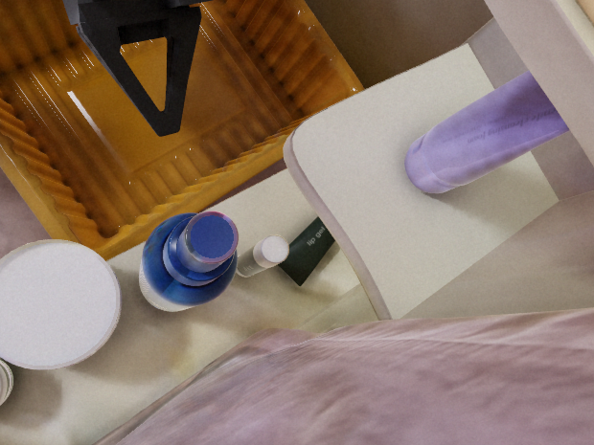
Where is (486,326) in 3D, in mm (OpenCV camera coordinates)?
(42, 23, 109)

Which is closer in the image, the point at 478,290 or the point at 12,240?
the point at 478,290

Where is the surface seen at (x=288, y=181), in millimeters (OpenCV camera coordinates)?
(-6, -29, 340)

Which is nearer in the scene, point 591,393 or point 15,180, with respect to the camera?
point 591,393

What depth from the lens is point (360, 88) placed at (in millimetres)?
411

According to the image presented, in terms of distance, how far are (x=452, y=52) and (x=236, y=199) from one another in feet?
0.53

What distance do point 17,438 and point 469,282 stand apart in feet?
0.81

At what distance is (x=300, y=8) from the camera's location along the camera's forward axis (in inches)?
16.05

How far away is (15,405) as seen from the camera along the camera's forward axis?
0.863 feet

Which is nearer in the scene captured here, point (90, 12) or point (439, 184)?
point (439, 184)

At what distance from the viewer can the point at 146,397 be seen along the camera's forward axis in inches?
11.22

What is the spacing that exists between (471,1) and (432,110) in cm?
31.8

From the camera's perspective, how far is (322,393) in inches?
4.33

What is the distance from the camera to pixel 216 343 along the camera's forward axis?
0.30 meters

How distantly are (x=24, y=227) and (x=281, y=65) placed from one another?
0.25m

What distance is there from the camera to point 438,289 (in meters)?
0.21

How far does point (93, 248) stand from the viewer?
0.33 metres
